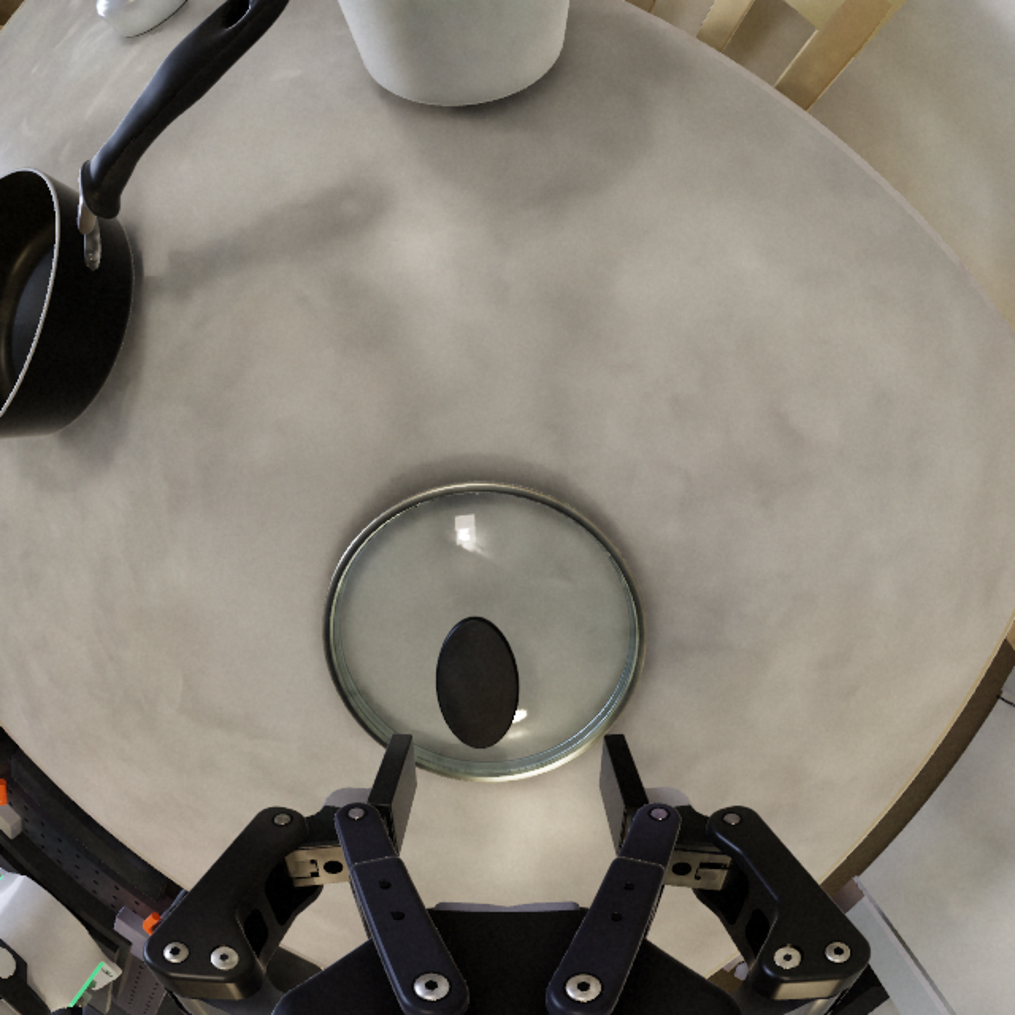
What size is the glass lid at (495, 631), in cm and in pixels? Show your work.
Actual size ~ 16.6 cm
Endpoints: (322, 631), (646, 631)
Size in the image = 646 - 322 = 324 px
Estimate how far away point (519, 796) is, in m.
0.280
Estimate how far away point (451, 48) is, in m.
0.173
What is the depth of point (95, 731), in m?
0.281
